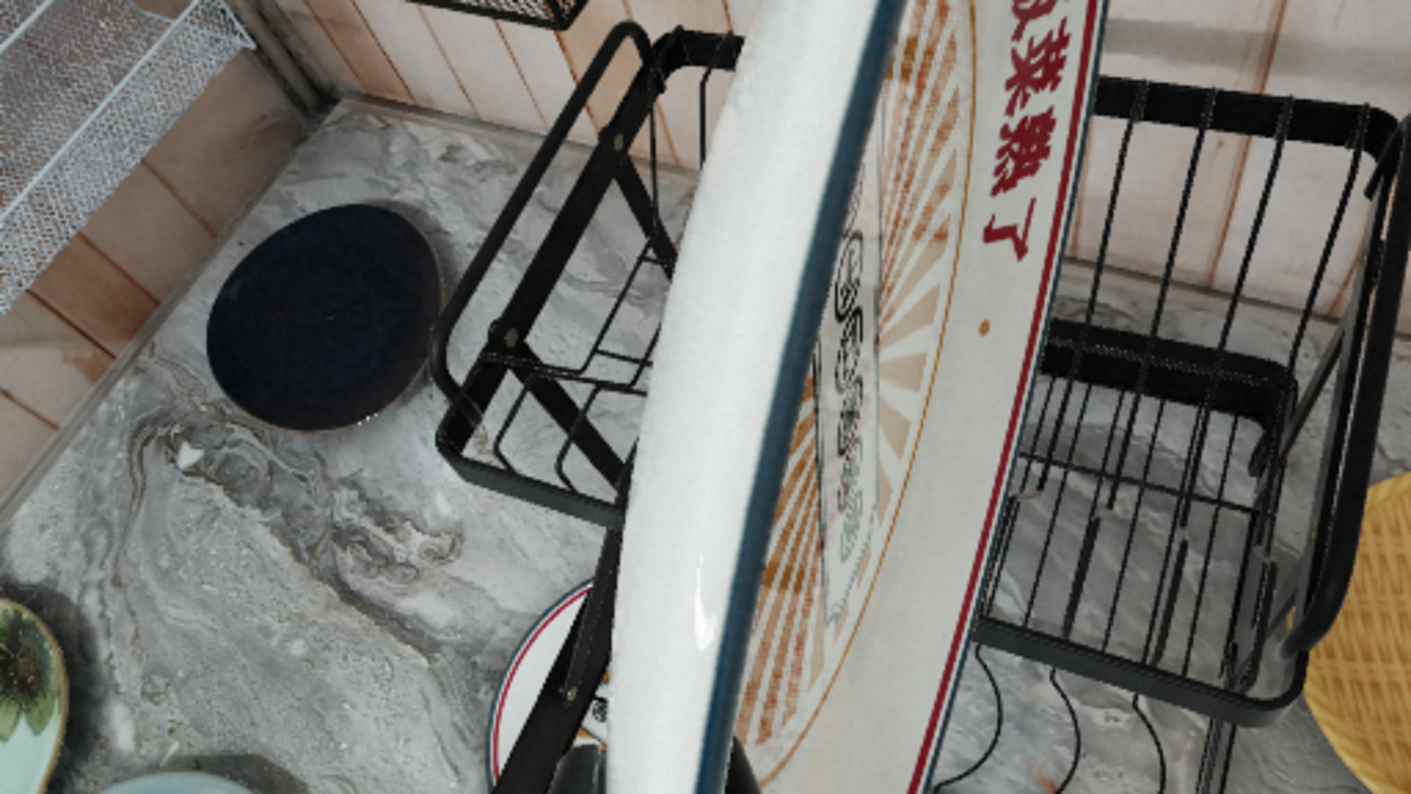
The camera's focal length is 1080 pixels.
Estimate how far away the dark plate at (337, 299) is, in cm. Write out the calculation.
Physical size ~ 16.8 cm
Edges: (239, 410), (418, 231)
Apparent size = sqrt((418 - 239)**2 + (410 - 231)**2) = 253 px
Depth = focal length * physical size / apparent size = 1080 * 16.8 / 253 = 71.7 cm
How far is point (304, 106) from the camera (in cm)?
92.1
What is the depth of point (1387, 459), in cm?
53.0
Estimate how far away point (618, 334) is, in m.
0.683
